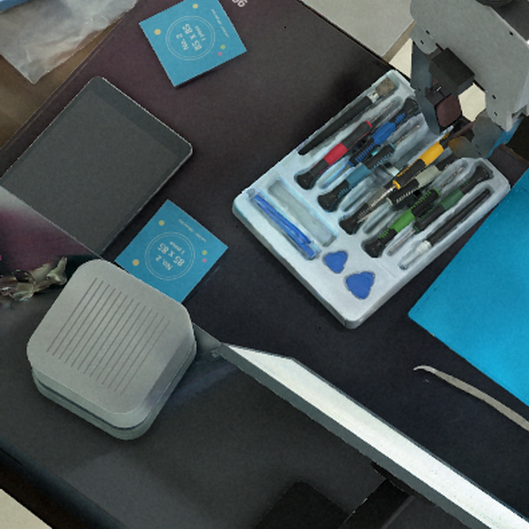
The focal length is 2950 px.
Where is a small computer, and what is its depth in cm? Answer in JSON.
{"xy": [110, 313], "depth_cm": 281.6}
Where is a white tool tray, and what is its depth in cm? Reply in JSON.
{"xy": [339, 302], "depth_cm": 305.6}
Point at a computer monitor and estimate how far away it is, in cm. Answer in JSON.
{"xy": [361, 430], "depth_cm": 277.1}
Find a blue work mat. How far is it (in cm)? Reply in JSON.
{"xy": [526, 254], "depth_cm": 308.9}
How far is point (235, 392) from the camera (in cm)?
286.9
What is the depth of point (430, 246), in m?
3.077
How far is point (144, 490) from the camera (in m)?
2.834
